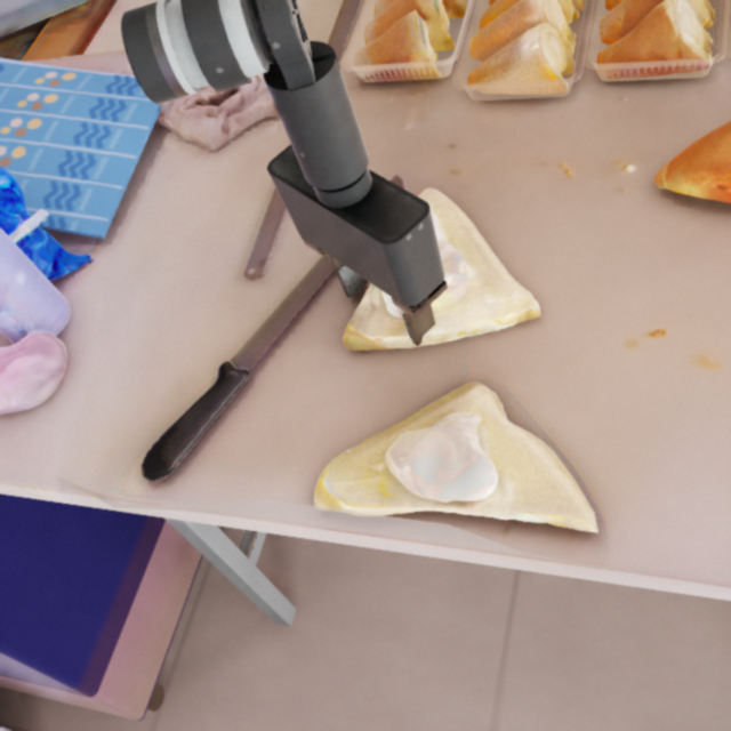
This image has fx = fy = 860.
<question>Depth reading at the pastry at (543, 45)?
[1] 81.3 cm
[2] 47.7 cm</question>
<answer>1</answer>
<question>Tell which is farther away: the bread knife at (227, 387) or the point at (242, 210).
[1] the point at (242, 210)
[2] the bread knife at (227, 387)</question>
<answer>1</answer>
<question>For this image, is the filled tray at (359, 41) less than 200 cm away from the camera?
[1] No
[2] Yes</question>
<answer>2</answer>
